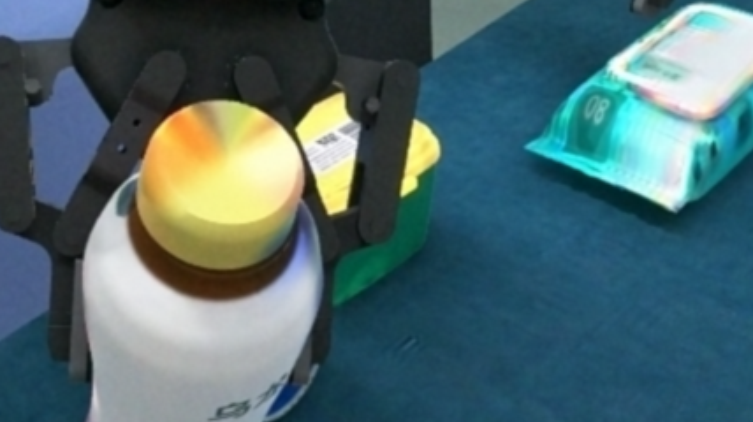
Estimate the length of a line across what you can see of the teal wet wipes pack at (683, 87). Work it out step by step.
Real size ≈ 8.9 cm
Edge pixels: (638, 39), (746, 154)
Size in pixels = sqrt((746 - 638)^2 + (154 - 39)^2) = 158 px
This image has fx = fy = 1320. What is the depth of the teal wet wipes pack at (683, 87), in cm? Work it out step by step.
Depth = focal length * real size / size in pixels = 1320 * 8.9 / 158 = 74.4 cm
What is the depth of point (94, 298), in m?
0.36
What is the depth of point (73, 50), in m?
0.41
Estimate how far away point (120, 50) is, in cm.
40.6
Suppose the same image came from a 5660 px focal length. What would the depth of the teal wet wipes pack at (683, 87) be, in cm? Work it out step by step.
Depth = focal length * real size / size in pixels = 5660 * 8.9 / 158 = 318.8 cm
